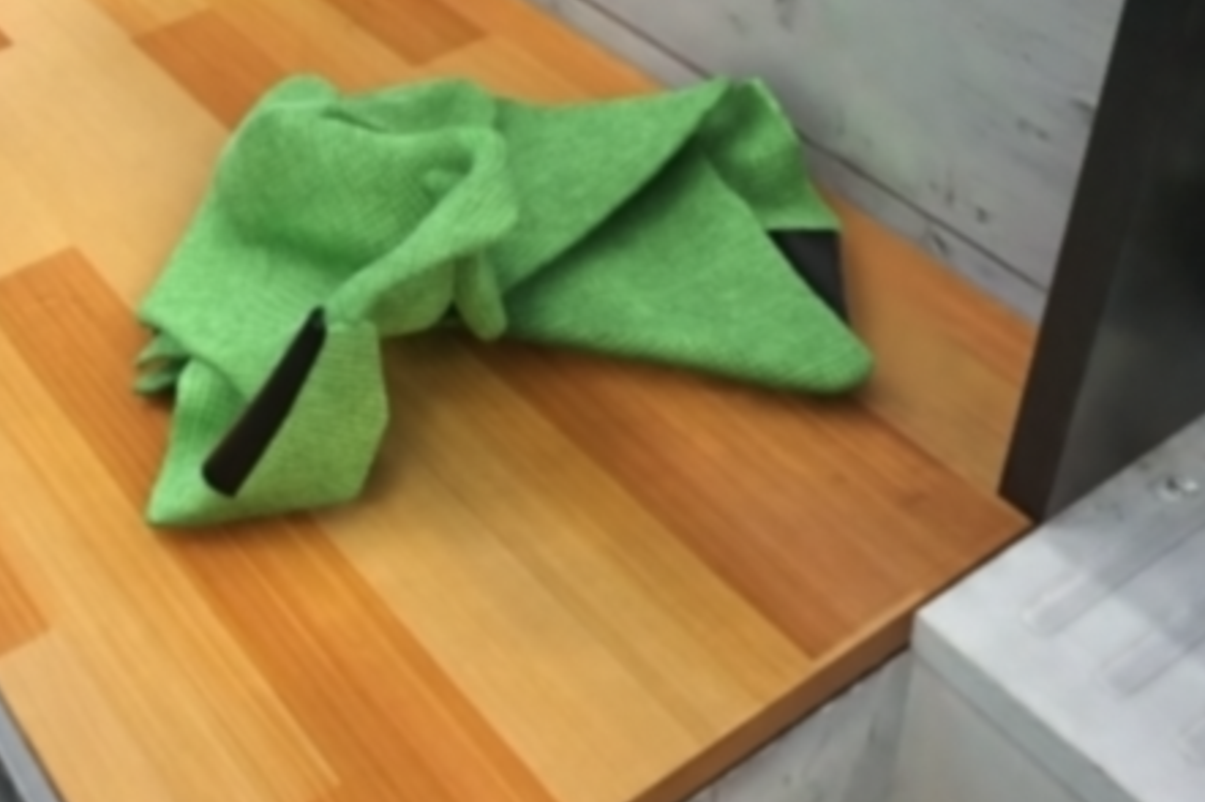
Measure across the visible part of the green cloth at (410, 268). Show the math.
Real span ≈ 17.3 cm
Opposite edges: (148, 327), (809, 180)
Span in pixels = √((809 − 148)² + (327 − 180)²) = 677 px
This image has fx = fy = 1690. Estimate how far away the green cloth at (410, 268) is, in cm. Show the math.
Distance from the camera = focal length × real span ÷ span in pixels = 1690 × 17.3 ÷ 677 = 43.2 cm
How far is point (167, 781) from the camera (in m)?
0.331
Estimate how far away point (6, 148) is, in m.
0.504
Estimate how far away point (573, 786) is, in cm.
32.2
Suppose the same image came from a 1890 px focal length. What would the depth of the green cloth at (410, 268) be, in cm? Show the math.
Distance from the camera = focal length × real span ÷ span in pixels = 1890 × 17.3 ÷ 677 = 48.3 cm
